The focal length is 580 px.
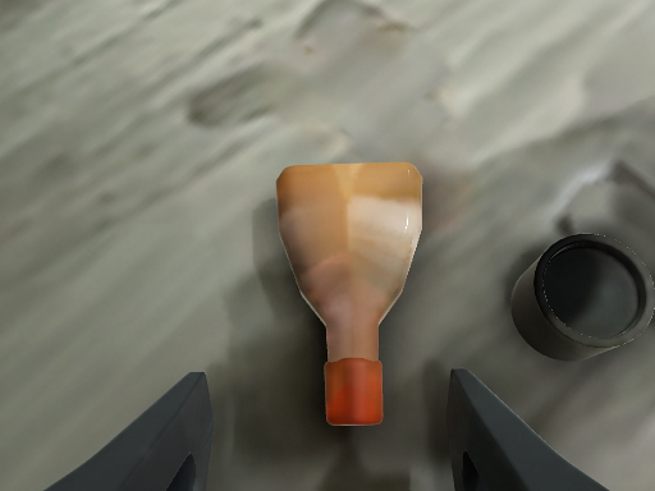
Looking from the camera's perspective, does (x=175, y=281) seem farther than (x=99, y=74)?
No

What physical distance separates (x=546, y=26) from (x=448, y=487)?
125 mm

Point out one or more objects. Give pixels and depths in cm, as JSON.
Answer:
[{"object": "small orange bottle", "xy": [374, 209], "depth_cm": 12.8}, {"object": "small black cap", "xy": [592, 302], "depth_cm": 11.9}]

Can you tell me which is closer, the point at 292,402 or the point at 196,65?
the point at 292,402

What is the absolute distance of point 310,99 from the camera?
0.515 ft

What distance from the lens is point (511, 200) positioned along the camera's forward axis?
0.145 metres

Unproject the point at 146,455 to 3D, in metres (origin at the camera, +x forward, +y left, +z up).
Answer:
(0.077, 0.024, -0.028)

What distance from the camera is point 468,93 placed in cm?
15.6

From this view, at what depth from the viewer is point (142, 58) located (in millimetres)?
163

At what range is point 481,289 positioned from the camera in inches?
5.40

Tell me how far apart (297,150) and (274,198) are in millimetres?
15

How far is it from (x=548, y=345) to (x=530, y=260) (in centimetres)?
2.4

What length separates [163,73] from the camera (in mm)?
161

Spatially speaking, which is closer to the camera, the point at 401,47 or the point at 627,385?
the point at 627,385

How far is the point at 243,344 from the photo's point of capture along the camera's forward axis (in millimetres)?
135

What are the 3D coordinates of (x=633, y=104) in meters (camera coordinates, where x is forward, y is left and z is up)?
(0.153, -0.081, 0.038)

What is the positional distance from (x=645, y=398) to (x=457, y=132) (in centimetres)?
7.7

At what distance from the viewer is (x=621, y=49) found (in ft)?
0.520
